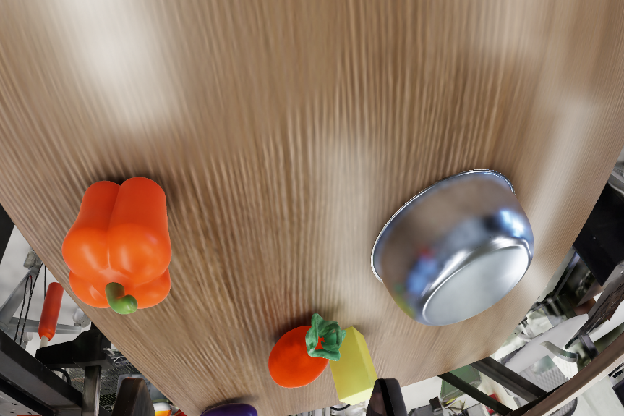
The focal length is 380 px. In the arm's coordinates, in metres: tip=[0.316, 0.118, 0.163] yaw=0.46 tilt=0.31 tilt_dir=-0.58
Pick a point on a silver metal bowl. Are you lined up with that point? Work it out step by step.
Silver metal bowl: pixel (447, 246)
Spot straight below the gripper: (229, 176)
Offset right in the image ≈ 0.113 m
Offset up in the image ≈ -0.031 m
Image right, in the arm's axes = (cos(yaw), sin(yaw)) = (cos(0.46), sin(0.46)) = (0.896, 0.444)
Image up, in the arm's axes = (-sin(yaw), cos(yaw)) = (-0.444, 0.896)
Move = offset right × image right + offset up × image up = 0.113 × (0.896, 0.444) + (-0.031) × (-0.444, 0.896) = (0.115, 0.022) m
Goal = tip + move = (0.316, 0.118) + (0.115, 0.022) = (0.431, 0.140) m
Length of the move = √(0.115² + 0.022²) = 0.117 m
Lined up (within 0.02 m)? 0.117 ≥ 0.02, so no
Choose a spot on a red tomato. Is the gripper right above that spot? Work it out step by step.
Red tomato: pixel (302, 350)
Spot straight below the gripper: (229, 176)
Offset right in the image ≈ 0.039 m
Offset up in the image ≈ -0.142 m
Image right, in the arm's axes = (cos(yaw), sin(yaw)) = (cos(0.46), sin(0.46)) = (0.896, 0.444)
Image up, in the arm's axes = (-sin(yaw), cos(yaw)) = (-0.444, 0.896)
Move = offset right × image right + offset up × image up = 0.039 × (0.896, 0.444) + (-0.142) × (-0.444, 0.896) = (0.098, -0.110) m
Goal = tip + move = (0.316, 0.118) + (0.098, -0.110) = (0.414, 0.008) m
Length of the move = √(0.098² + (-0.110)²) = 0.147 m
Lined up (within 0.02 m)? 0.147 ≥ 0.02, so no
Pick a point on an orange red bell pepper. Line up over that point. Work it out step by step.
Orange red bell pepper: pixel (113, 252)
Spot straight below the gripper: (229, 176)
Offset right in the image ≈ -0.047 m
Offset up in the image ≈ 0.013 m (measured parallel to the ground, though from here the point appears below the landing spot)
Image right, in the arm's axes = (cos(yaw), sin(yaw)) = (cos(0.46), sin(0.46)) = (0.896, 0.444)
Image up, in the arm's axes = (-sin(yaw), cos(yaw)) = (-0.444, 0.896)
Move = offset right × image right + offset up × image up = -0.047 × (0.896, 0.444) + 0.013 × (-0.444, 0.896) = (-0.048, -0.009) m
Goal = tip + move = (0.316, 0.118) + (-0.048, -0.009) = (0.268, 0.109) m
Length of the move = √((-0.048)² + (-0.009)²) = 0.049 m
Lined up before moving (within 0.02 m)? 0.049 ≥ 0.02, so no
